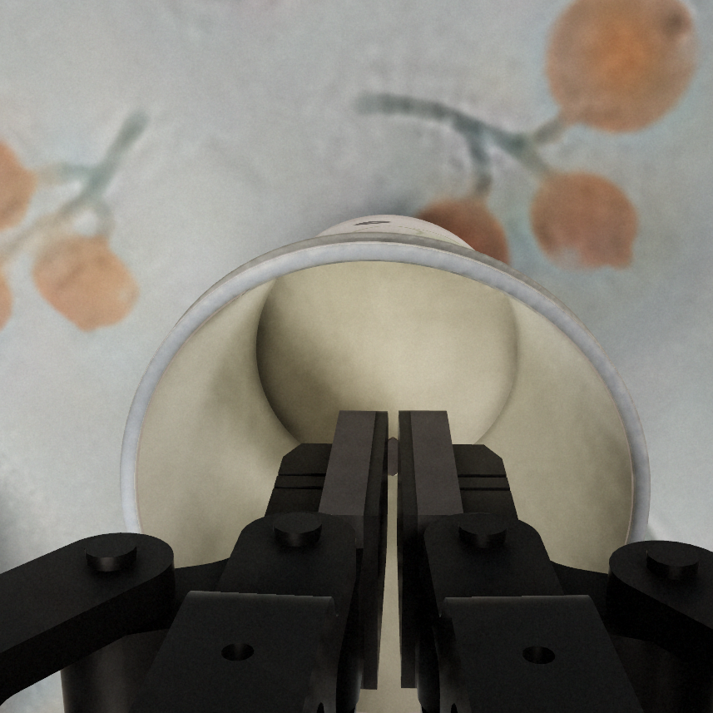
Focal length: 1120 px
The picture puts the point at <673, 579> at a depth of 4.2 inches.
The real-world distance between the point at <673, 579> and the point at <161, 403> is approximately 3.1 inches.
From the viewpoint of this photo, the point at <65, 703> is 4.4 inches away.
